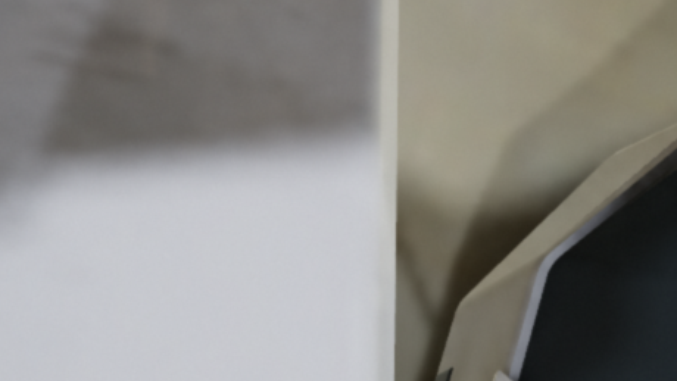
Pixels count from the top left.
Question: In three-dimensional space, how far apart are point x=0, y=58 and point x=373, y=253?
Answer: 4.8 cm

Question: In three-dimensional space, how far apart are point x=99, y=262 and point x=121, y=47?
Answer: 4.3 cm

Question: In three-dimensional space, how far apart are point x=505, y=133 and point x=84, y=347?
Answer: 57.8 cm

